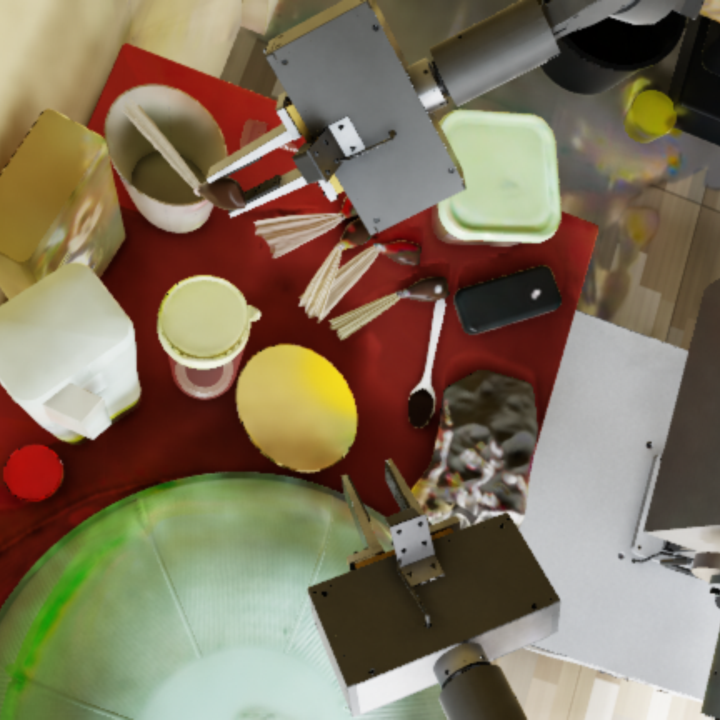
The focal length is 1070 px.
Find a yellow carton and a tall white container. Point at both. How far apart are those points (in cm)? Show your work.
Yellow carton: at (47, 204), depth ≈ 89.5 cm
Tall white container: at (65, 320), depth ≈ 81.4 cm
Gap across the image ≈ 10.9 cm
Depth gap = 89.5 − 81.4 = 8.1 cm
Straight-line distance = √(gap across the image² + depth gap²) = √(10.9² + 8.1²) = 13.6 cm
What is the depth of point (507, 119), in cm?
117.0
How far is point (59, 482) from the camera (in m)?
1.071
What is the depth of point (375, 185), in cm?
80.6
